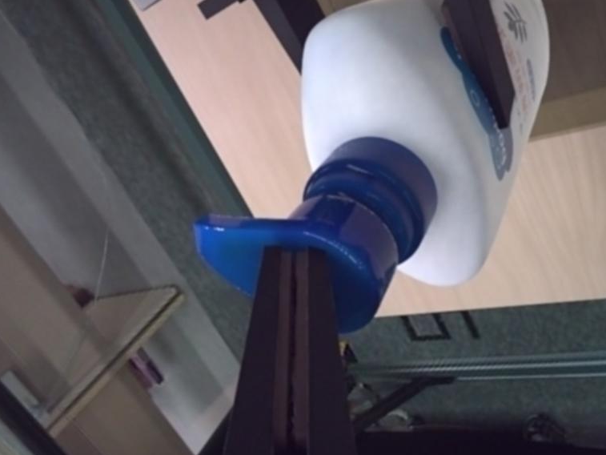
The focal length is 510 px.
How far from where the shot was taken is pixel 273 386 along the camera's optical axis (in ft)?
0.273

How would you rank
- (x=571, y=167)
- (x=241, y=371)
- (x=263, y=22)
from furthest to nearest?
(x=263, y=22) > (x=571, y=167) > (x=241, y=371)

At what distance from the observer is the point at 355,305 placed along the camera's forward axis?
0.384ft

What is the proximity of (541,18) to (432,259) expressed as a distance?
0.176 meters

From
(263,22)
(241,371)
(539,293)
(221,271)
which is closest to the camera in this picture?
(241,371)

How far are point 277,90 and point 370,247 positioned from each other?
1.292 feet

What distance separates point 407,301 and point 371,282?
0.462 metres

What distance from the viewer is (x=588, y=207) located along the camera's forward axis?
414 millimetres

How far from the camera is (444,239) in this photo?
15.7 centimetres

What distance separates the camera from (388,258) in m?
0.118

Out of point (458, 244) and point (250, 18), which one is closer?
point (458, 244)

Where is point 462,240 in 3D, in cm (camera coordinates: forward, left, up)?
(15.8, -5.0, -0.4)

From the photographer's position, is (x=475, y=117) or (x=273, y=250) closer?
(x=273, y=250)

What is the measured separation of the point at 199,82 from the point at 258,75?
7.3 cm

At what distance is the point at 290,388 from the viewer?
8.7 cm

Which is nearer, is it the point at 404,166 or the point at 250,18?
the point at 404,166

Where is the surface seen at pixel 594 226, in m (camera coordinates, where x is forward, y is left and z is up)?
(0.420, -0.242, 0.001)

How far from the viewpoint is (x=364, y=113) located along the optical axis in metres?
0.144

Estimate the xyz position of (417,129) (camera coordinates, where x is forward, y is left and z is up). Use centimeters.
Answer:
(14.1, -3.2, 2.7)

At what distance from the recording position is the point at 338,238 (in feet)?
0.360

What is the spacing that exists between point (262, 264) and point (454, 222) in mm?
71

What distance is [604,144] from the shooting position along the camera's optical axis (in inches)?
15.05

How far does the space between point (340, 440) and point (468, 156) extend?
96 mm
